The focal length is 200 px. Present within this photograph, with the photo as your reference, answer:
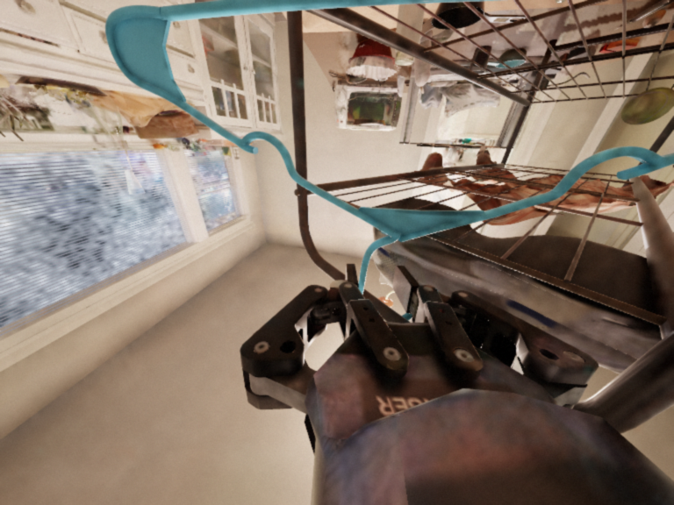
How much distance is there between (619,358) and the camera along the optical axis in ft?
0.363

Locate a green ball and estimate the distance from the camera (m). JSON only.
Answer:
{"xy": [656, 97], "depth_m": 0.405}

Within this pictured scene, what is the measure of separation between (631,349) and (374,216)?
0.153 metres

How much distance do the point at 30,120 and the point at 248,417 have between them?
6.587ft

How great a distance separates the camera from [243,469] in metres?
1.073

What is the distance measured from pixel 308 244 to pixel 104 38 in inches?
59.54

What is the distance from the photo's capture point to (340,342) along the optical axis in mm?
1770

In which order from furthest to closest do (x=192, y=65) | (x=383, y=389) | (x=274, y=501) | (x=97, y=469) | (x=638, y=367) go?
(x=192, y=65), (x=97, y=469), (x=274, y=501), (x=638, y=367), (x=383, y=389)

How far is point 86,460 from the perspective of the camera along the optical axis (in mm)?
1074

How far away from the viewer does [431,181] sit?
49.0 centimetres

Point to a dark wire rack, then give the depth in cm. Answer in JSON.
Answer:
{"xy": [405, 43], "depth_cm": 26.4}

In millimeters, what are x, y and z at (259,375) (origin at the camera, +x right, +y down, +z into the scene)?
(-28, 45, 74)

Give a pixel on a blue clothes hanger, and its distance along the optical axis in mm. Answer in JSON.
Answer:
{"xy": [144, 31], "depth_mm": 131}

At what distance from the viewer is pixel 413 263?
0.632ft

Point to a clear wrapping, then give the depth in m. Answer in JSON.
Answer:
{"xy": [455, 99], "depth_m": 0.855}

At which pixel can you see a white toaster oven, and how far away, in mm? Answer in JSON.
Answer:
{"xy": [385, 105], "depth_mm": 1069}

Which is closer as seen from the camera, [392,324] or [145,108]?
[392,324]

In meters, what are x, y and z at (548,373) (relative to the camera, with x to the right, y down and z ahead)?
(0.079, 0.045, 0.076)

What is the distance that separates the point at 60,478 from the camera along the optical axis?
1.016m

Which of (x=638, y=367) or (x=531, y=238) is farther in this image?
(x=531, y=238)

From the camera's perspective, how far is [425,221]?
152mm

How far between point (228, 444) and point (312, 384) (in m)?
1.628
